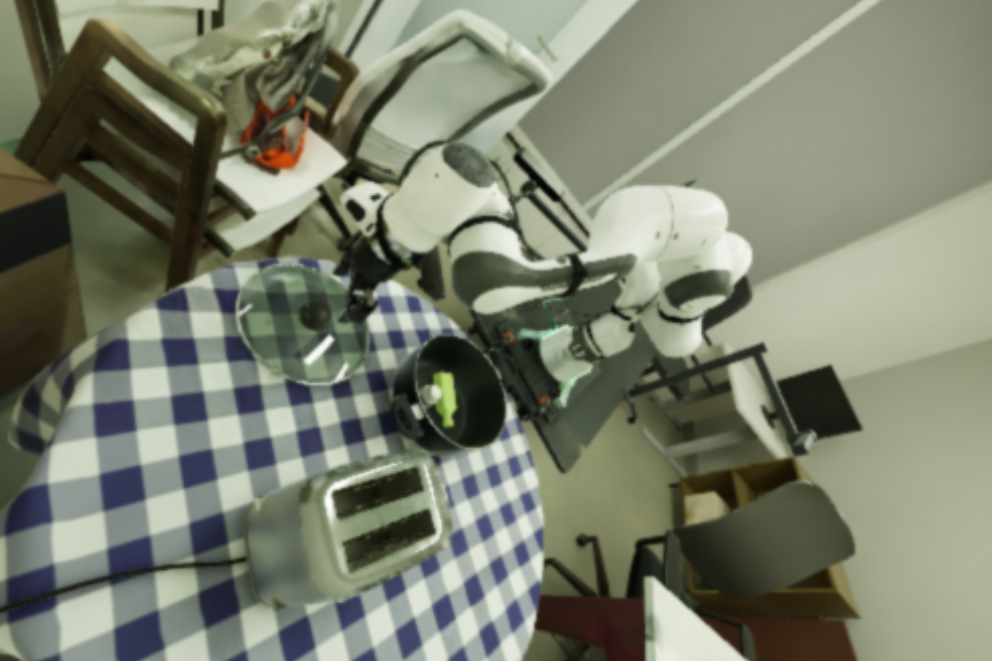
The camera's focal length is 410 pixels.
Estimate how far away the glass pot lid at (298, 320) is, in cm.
73.6
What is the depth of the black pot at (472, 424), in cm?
88.4
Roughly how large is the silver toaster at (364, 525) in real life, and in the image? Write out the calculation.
True size: about 27.1 cm
Opposite edges: (248, 564), (447, 498)
Apparent size = sqrt((447 - 248)^2 + (564 - 498)^2) = 210 px
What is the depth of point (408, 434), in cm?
68.2
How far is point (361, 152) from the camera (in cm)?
132.1
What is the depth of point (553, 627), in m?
1.322
